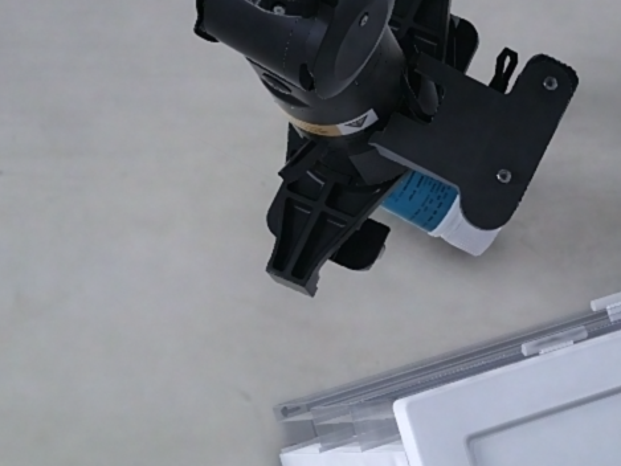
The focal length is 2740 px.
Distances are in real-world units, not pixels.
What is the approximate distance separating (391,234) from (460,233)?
0.130 feet

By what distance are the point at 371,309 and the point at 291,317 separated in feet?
0.130

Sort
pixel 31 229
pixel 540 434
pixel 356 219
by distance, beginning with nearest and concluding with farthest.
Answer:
pixel 540 434
pixel 356 219
pixel 31 229

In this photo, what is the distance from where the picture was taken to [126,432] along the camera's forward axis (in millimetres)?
1286

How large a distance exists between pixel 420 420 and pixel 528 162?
0.141m

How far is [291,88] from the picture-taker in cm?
110.0

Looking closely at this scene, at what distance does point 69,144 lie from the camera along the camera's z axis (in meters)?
1.291

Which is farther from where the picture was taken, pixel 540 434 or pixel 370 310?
pixel 370 310

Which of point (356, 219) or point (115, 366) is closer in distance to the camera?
point (356, 219)

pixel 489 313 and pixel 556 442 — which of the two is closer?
pixel 556 442

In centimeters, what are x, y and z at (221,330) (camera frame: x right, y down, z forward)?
(-4.2, 4.6, 130.1)

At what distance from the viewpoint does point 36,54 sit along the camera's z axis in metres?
1.290

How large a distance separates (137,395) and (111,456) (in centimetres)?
3.1

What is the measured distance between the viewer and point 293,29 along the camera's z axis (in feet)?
3.445

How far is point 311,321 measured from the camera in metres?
1.312

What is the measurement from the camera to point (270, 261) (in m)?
1.205

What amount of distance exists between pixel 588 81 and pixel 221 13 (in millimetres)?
339

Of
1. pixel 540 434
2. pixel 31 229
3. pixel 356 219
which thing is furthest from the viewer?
pixel 31 229

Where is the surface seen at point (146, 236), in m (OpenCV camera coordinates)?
(-0.077, 0.002, 1.296)

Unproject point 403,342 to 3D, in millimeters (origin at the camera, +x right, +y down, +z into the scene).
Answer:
(45, 53, 1322)

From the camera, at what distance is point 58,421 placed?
1278mm

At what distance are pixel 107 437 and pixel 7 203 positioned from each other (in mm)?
119

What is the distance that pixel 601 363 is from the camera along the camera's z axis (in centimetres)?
109.6
